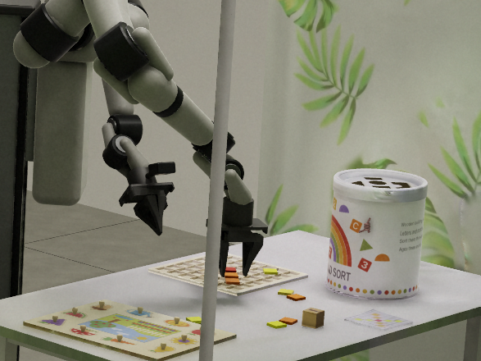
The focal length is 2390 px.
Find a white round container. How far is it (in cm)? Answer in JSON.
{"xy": [365, 231], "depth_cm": 446.5}
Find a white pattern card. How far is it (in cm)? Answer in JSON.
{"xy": [385, 319], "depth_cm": 436.3}
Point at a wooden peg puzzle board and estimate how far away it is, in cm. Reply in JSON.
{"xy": [143, 342], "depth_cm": 410.8}
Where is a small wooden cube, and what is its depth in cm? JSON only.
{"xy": [309, 318], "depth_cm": 428.2}
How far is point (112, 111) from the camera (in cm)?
492.7
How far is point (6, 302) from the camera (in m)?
4.33
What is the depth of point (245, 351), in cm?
411.8
